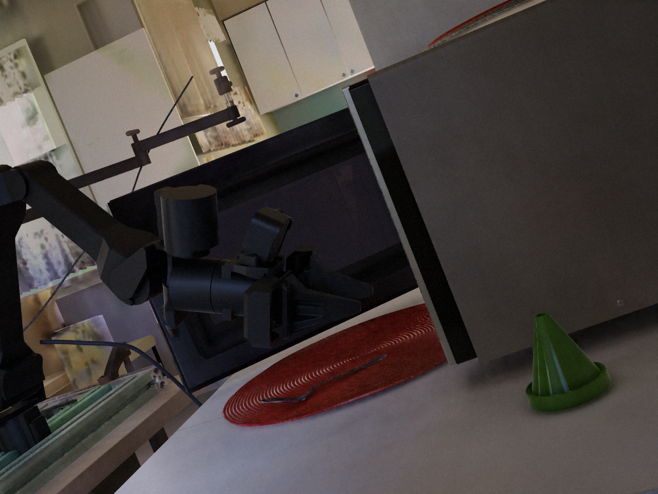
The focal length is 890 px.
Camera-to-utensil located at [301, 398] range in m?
1.019 metres
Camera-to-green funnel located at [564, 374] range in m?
0.703 metres
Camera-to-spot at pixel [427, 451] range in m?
0.726 metres
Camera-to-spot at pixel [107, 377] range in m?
1.402 metres
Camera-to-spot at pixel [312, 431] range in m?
0.897 metres
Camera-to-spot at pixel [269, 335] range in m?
0.832 metres
